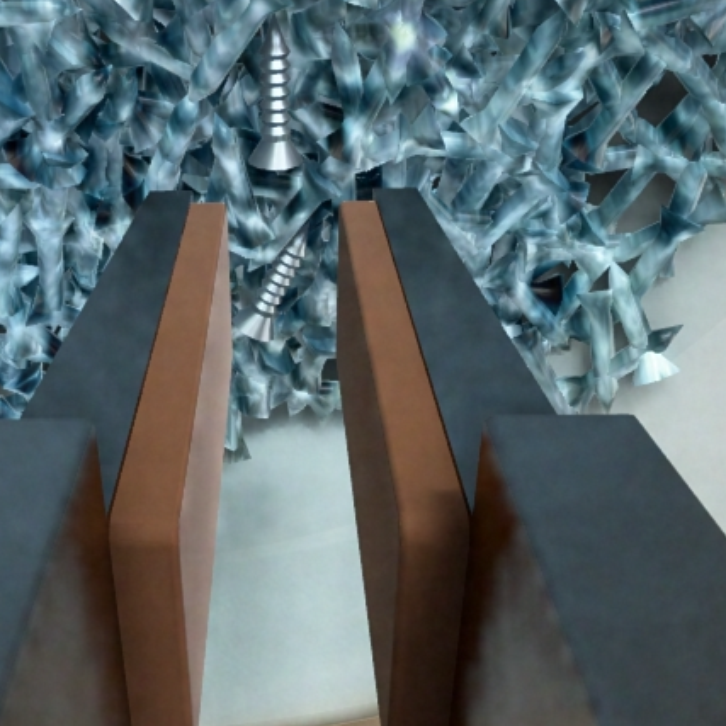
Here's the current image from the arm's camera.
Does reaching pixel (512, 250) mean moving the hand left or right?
Right.

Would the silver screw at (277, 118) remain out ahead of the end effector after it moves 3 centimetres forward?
No.

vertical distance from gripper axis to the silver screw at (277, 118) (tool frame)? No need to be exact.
Up 1 centimetre.

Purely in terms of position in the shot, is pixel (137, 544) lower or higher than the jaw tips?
Pixel (137, 544) is lower in the shot.

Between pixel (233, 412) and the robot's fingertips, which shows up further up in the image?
The robot's fingertips are further up in the image.

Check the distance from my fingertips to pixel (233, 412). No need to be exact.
Approximately 3 centimetres.

